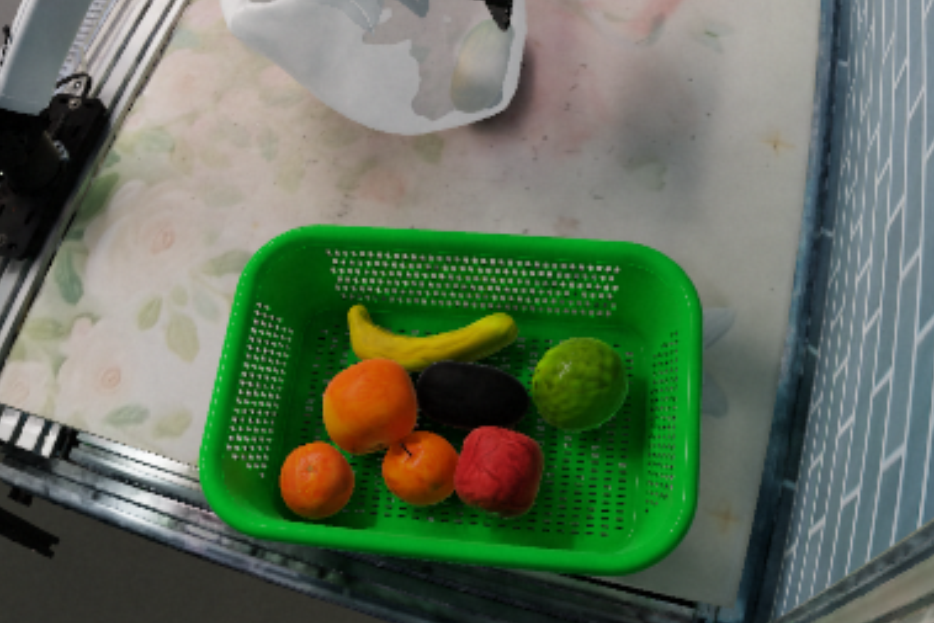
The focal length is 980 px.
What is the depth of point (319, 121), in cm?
98.0
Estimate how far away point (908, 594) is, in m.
0.308
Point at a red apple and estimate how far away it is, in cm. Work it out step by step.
Pixel: (511, 469)
Edges: (458, 458), (541, 479)
Size in pixels = sqrt((541 - 458)^2 + (479 - 458)^2) = 86 px
Real size: about 6.6 cm
Depth = focal length * real size / size in pixels = 980 * 6.6 / 86 = 75.2 cm
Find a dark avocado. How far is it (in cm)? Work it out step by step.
Pixel: (479, 395)
Edges: (416, 387), (529, 406)
Size in pixels = sqrt((529 - 416)^2 + (406 - 387)^2) = 115 px
Real size: about 9.2 cm
Depth = focal length * real size / size in pixels = 980 * 9.2 / 115 = 78.4 cm
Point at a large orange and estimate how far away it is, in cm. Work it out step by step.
Pixel: (385, 407)
Edges: (325, 420), (413, 391)
Size in pixels = sqrt((413 - 325)^2 + (420 - 391)^2) = 93 px
Real size: about 7.4 cm
Depth = focal length * real size / size in pixels = 980 * 7.4 / 93 = 78.0 cm
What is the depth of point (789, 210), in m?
0.857
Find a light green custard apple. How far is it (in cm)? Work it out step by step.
Pixel: (568, 370)
Edges: (536, 406), (623, 362)
Size in pixels = sqrt((623 - 536)^2 + (406 - 362)^2) = 97 px
Real size: about 7.6 cm
Depth = focal length * real size / size in pixels = 980 * 7.6 / 97 = 76.8 cm
